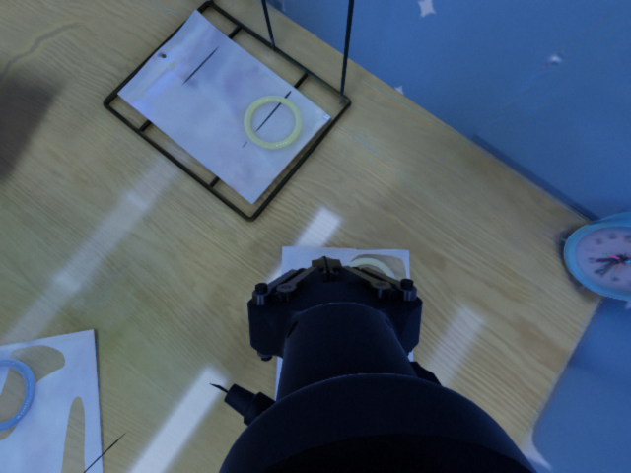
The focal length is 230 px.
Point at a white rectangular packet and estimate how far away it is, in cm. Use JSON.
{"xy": [221, 106], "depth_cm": 30.2}
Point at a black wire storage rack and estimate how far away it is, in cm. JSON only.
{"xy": [112, 111], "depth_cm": 30.1}
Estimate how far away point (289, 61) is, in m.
0.319
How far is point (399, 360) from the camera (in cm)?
6.8
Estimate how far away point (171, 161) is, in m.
0.295
